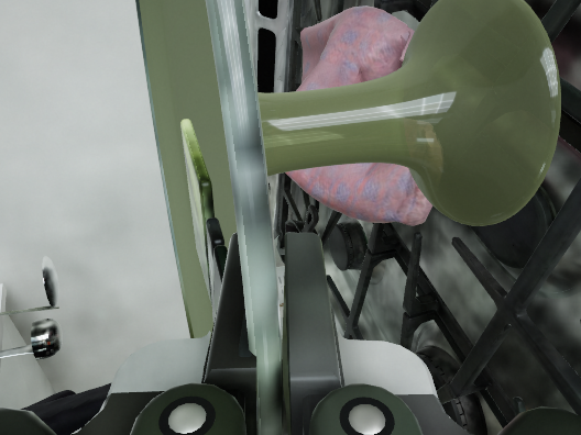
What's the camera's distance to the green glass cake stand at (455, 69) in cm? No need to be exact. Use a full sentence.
The depth of the green glass cake stand at (455, 69) is 16 centimeters.
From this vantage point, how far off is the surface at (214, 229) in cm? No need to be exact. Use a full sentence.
The depth of the surface at (214, 229) is 14 centimeters.
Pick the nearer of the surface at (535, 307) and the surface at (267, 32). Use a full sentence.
Of the surface at (535, 307) and the surface at (267, 32), the shallower in depth is the surface at (535, 307).
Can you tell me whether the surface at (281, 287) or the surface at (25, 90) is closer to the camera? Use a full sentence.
From the camera's viewpoint, the closer of the surface at (281, 287) and the surface at (25, 90) is the surface at (25, 90).
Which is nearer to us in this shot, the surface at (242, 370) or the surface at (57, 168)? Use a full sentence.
Between the surface at (242, 370) and the surface at (57, 168), the one more in the foreground is the surface at (242, 370).
